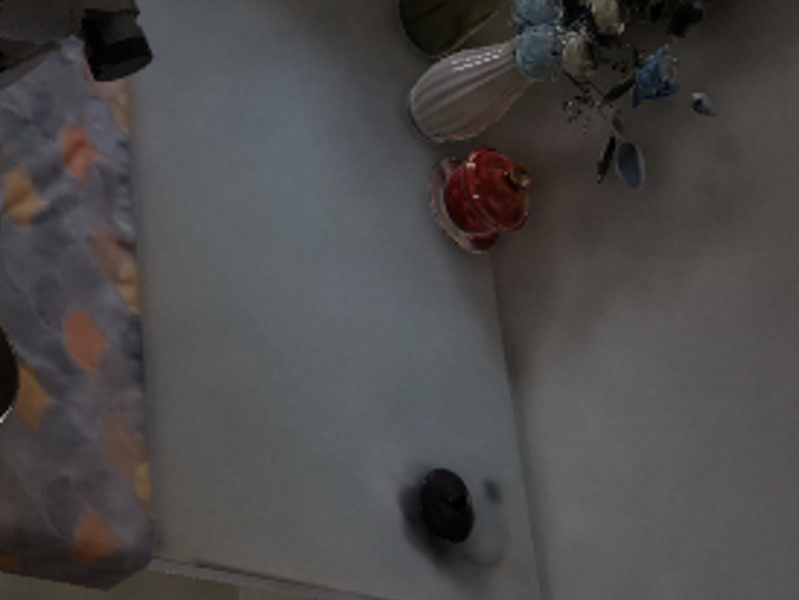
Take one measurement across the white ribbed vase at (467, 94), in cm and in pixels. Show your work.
Real span ≈ 9.3 cm
Edges: (452, 55), (482, 130)
Span in the image = √((482 − 452)² + (130 − 55)²) = 81 px
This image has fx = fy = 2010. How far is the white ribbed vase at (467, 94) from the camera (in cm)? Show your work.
Depth = focal length × real span ÷ span in the image = 2010 × 9.3 ÷ 81 = 230.8 cm
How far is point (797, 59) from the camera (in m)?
2.081
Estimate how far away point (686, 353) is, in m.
2.091
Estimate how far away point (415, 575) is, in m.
2.049
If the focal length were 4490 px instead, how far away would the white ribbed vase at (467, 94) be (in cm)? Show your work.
Depth = focal length × real span ÷ span in the image = 4490 × 9.3 ÷ 81 = 515.5 cm
